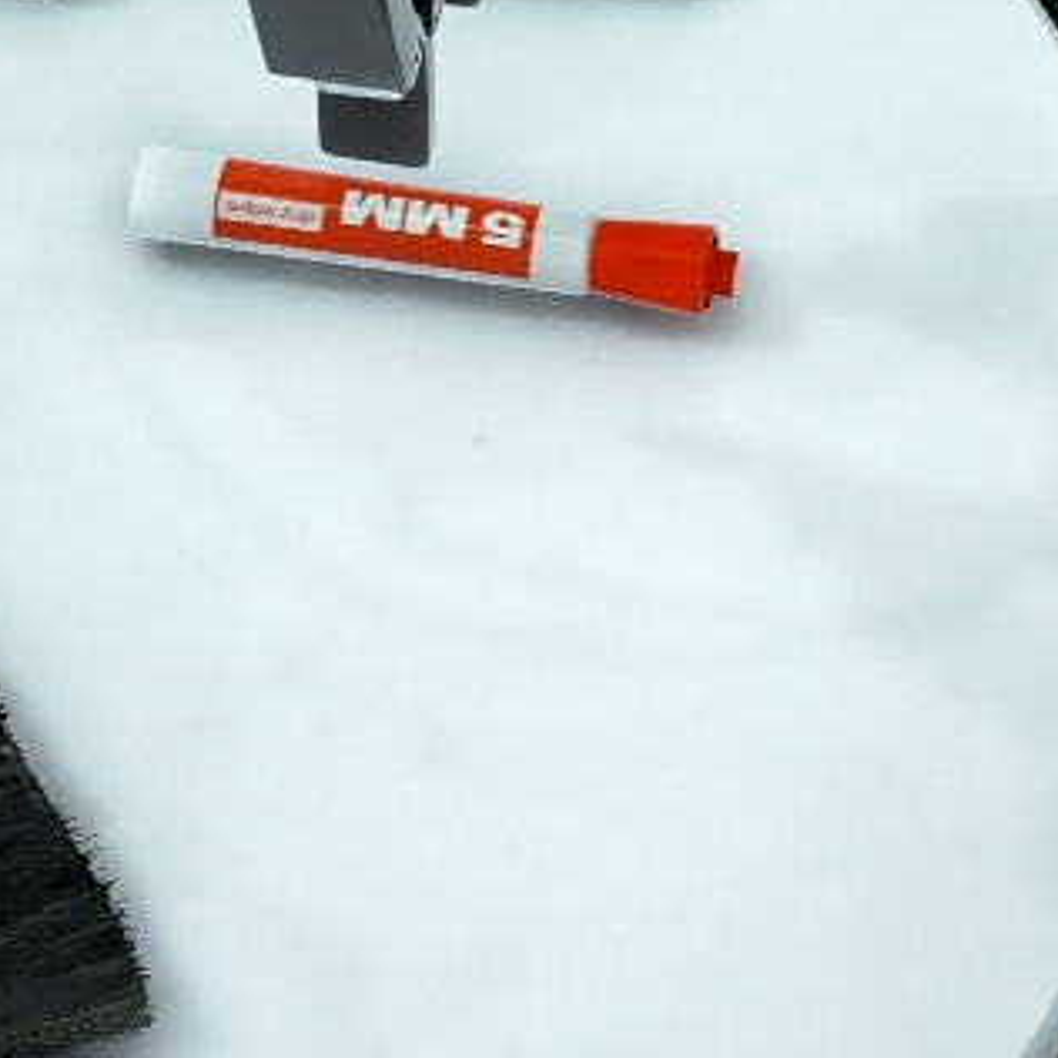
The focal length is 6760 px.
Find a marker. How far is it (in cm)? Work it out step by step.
Position in the image: (390, 232)
Edges: (130, 188), (589, 254)
Apparent size = sqrt((589 - 130)**2 + (254 - 188)**2) = 464 px
Real size ~ 9.2 cm
Depth = focal length * real size / apparent size = 6760 * 9.2 / 464 = 134.0 cm
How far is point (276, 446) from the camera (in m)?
1.313
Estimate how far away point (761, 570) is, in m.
1.290
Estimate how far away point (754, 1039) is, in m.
1.217
